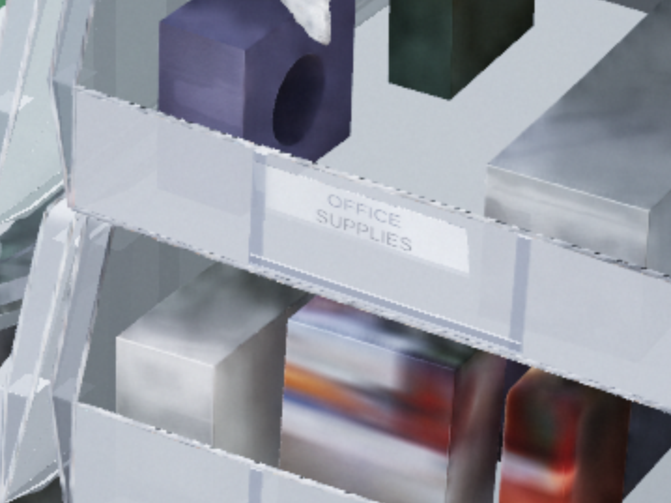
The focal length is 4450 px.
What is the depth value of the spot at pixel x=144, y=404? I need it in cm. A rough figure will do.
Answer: 161 centimetres
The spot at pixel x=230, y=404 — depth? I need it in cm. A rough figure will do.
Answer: 161 centimetres
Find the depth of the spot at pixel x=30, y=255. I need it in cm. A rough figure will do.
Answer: 167 centimetres
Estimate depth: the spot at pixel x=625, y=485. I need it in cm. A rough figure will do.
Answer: 164 centimetres
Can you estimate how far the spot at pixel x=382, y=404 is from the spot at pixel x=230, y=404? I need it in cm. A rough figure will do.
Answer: 7 centimetres
